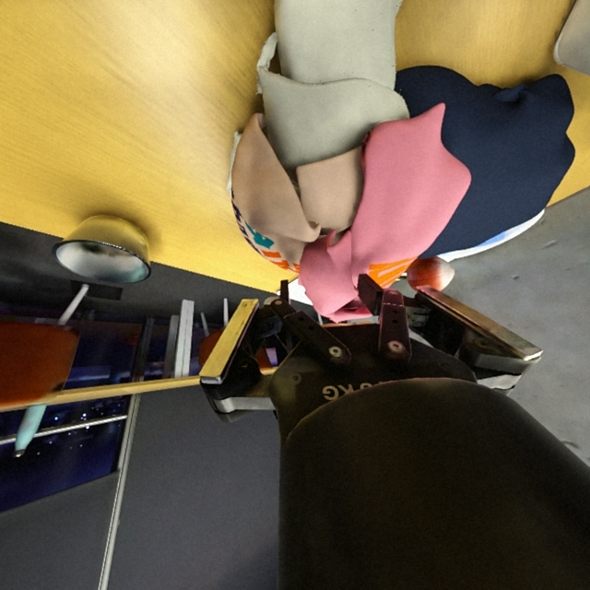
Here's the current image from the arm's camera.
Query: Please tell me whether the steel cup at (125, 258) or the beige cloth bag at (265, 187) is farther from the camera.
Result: steel cup
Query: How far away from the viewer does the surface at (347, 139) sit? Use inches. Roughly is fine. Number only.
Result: 5
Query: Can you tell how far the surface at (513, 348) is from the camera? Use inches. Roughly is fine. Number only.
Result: 3
